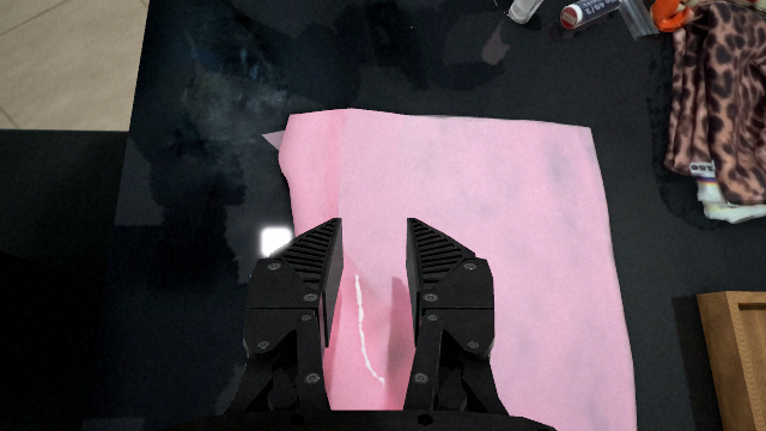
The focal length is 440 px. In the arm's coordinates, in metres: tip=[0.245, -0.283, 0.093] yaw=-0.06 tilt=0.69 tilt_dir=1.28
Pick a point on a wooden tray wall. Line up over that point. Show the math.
Wooden tray wall: pixel (746, 420)
Going straight down, the gripper lands at: (359, 261)
Error right in the image ≈ 0.273 m
Error up in the image ≈ -0.100 m
Image right, in the arm's axes = (cos(yaw), sin(yaw)) = (cos(-0.06), sin(-0.06)) = (0.998, -0.060)
Image up, in the arm's axes = (-sin(yaw), cos(yaw)) = (0.060, 0.998)
Move = error right * image right + error up * image up = 0.273 * (0.998, -0.060) + (-0.100) * (0.060, 0.998) = (0.266, -0.116) m
Target = tip + move = (0.245, -0.283) + (0.266, -0.116) = (0.511, -0.399) m
Distance to move = sqrt(0.266^2 + (-0.116)^2) = 0.290 m
Lined up to begin with (within 0.02 m)? 0.290 >= 0.02, so no
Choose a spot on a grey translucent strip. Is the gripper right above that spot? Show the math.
Grey translucent strip: pixel (644, 22)
Going straight down, the gripper lands at: (359, 261)
Error right in the image ≈ 0.264 m
Error up in the image ≈ 0.236 m
Image right, in the arm's axes = (cos(yaw), sin(yaw)) = (cos(-0.06), sin(-0.06)) = (0.998, -0.060)
Image up, in the arm's axes = (-sin(yaw), cos(yaw)) = (0.060, 0.998)
Move = error right * image right + error up * image up = 0.264 * (0.998, -0.060) + 0.236 * (0.060, 0.998) = (0.278, 0.220) m
Target = tip + move = (0.245, -0.283) + (0.278, 0.220) = (0.523, -0.063) m
Distance to move = sqrt(0.278^2 + 0.220^2) = 0.355 m
Lined up (within 0.02 m)? 0.355 >= 0.02, so no
